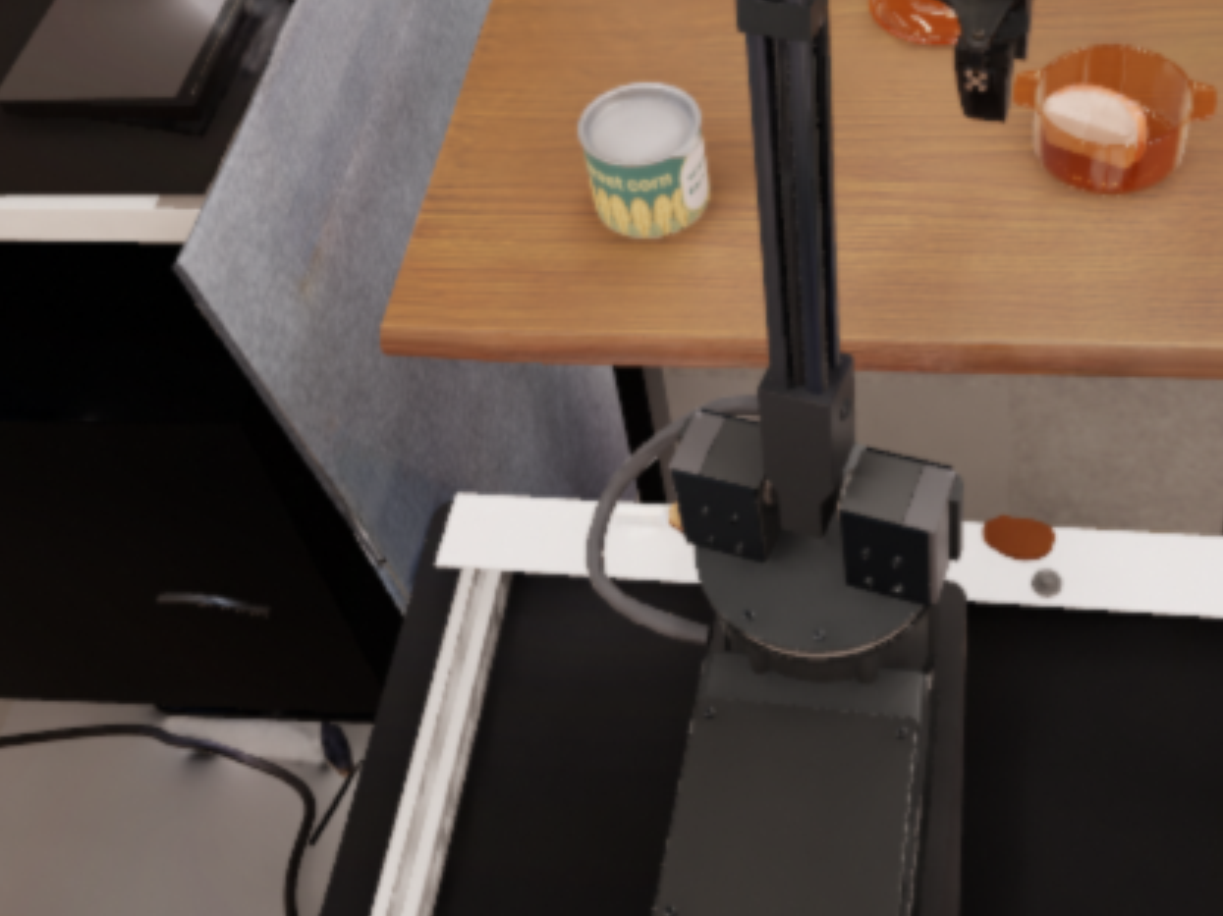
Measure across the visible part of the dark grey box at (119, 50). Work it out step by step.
Actual size ≈ 14.1 cm
Edges: (29, 40), (241, 64)
Size in pixels = √((241 − 29)² + (64 − 40)²) = 213 px
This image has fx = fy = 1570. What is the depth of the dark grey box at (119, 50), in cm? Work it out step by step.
Distance = focal length × actual size ÷ size in pixels = 1570 × 14.1 ÷ 213 = 103.9 cm
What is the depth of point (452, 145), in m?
0.935
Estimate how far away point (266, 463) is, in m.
1.189
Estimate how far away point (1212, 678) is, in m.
0.701
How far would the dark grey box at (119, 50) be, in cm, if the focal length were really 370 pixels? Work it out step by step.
Distance = focal length × actual size ÷ size in pixels = 370 × 14.1 ÷ 213 = 24.5 cm
